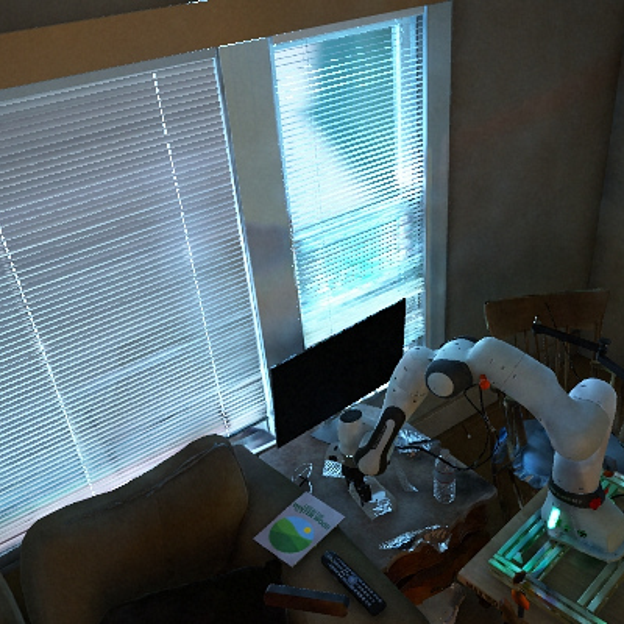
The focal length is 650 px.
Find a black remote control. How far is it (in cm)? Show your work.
Position in the image: (329, 557)
Edge pixels: (323, 553), (381, 611)
Apparent size = √((381 − 323)² + (611 − 553)²) = 82 px
Real size ≈ 20.8 cm
Depth = focal length × real size ÷ apparent size = 650 × 20.8 ÷ 82 = 164.9 cm
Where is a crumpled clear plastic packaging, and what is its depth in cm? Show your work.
Position in the image: (436, 537)
Edge pixels: (388, 539), (450, 539)
Apparent size = 450 − 388 = 62 px
Real size ≈ 18.2 cm
Depth = focal length × real size ÷ apparent size = 650 × 18.2 ÷ 62 = 190.8 cm
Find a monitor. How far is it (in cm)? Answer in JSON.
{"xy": [303, 376], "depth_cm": 215.8}
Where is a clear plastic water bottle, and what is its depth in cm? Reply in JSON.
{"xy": [448, 481], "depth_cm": 201.8}
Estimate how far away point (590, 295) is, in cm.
245.7
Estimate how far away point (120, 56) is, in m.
1.680
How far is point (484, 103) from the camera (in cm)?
247.9
